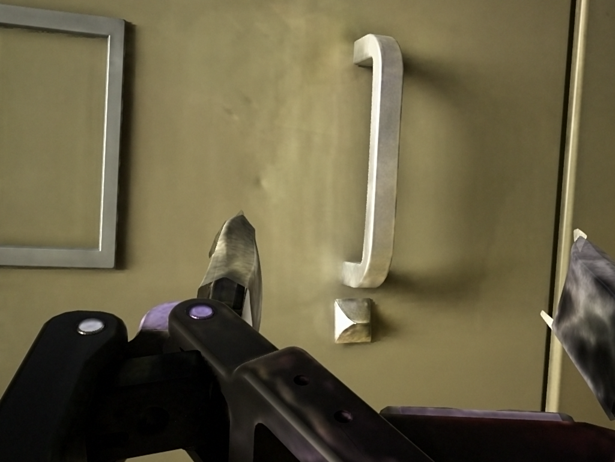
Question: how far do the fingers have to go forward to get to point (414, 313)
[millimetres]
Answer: Close to 76 millimeters.

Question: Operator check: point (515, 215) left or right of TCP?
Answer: Right, I think.

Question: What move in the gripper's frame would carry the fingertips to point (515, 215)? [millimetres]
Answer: Measured from the fingertips in the tool frame, point (515, 215) lies 65 millimeters right, 31 millimeters down and 101 millimeters forward.

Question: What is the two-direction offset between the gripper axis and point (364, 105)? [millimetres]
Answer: Move the gripper 1 millimeter to the left and 17 millimeters up.

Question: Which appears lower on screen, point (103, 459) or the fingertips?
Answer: Point (103, 459) is lower in the 2D image.

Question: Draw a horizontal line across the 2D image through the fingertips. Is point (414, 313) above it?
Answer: No.

